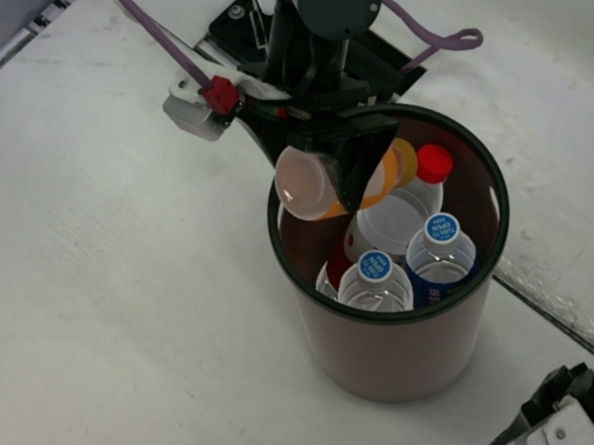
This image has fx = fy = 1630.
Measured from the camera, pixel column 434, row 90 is 1.65 metres away.
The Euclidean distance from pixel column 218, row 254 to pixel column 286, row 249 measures 0.20 metres.
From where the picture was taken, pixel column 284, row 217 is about 1.39 metres away.
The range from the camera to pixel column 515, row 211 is 1.58 metres.
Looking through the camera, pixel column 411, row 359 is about 1.39 metres away.
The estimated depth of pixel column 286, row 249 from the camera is 1.40 metres.
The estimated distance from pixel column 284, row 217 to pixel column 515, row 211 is 0.30 metres.
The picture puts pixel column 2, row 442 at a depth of 1.53 metres.
